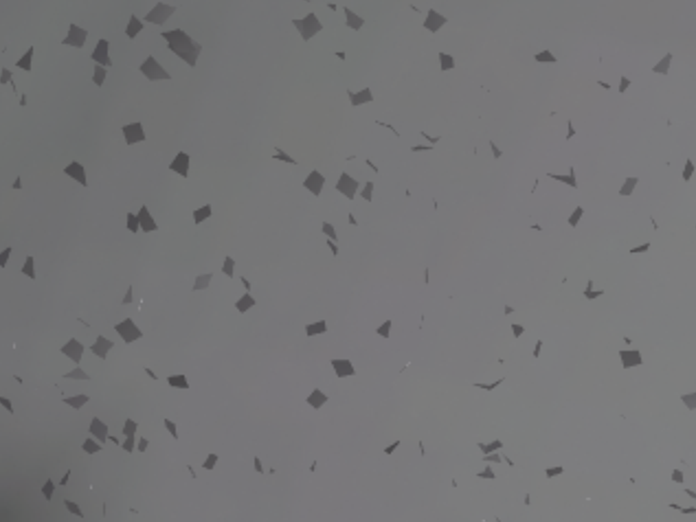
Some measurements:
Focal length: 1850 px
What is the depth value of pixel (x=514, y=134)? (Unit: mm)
68 mm
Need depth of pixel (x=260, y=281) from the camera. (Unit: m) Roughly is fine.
0.07 m
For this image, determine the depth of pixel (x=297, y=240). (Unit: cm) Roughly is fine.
7 cm
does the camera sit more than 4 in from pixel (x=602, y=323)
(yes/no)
no
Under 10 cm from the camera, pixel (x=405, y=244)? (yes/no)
yes
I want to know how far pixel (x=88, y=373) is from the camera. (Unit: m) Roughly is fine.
0.07 m
